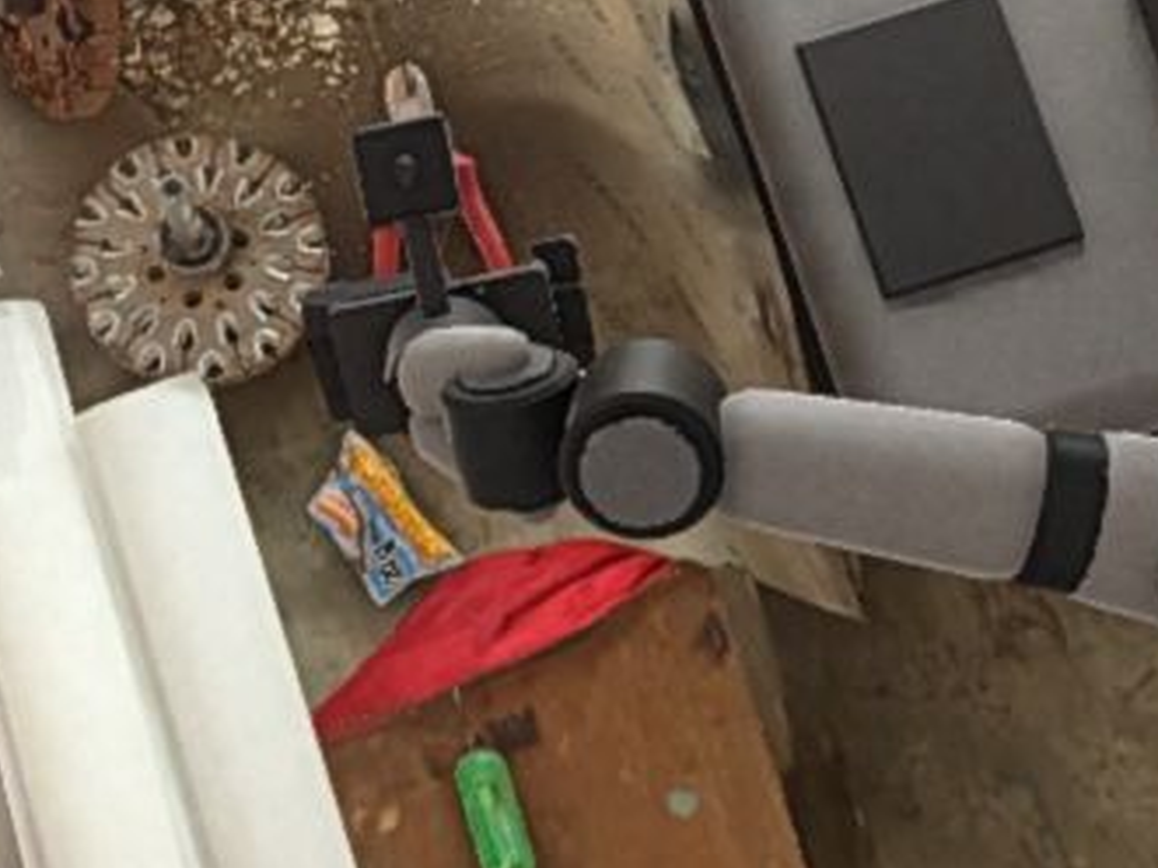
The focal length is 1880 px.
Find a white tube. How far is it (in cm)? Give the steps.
Pixel: (155, 456)
Edges: (182, 798), (321, 757)
Size in the image = √((321 − 182)² + (798 − 757)²) = 145 px
Physical size ≈ 7.3 cm
Distance = focal length × physical size / size in the image = 1880 × 7.3 / 145 = 94.6 cm
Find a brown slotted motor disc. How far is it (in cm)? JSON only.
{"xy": [176, 204], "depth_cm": 90.1}
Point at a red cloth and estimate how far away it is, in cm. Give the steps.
Pixel: (435, 638)
Edges: (457, 567), (503, 668)
Size in the image = √((503 − 457)² + (668 − 567)²) = 111 px
Physical size ≈ 6.1 cm
Distance = focal length × physical size / size in the image = 1880 × 6.1 / 111 = 103.3 cm
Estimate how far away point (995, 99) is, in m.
1.328
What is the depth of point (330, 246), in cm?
104.3
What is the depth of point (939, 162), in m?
1.324
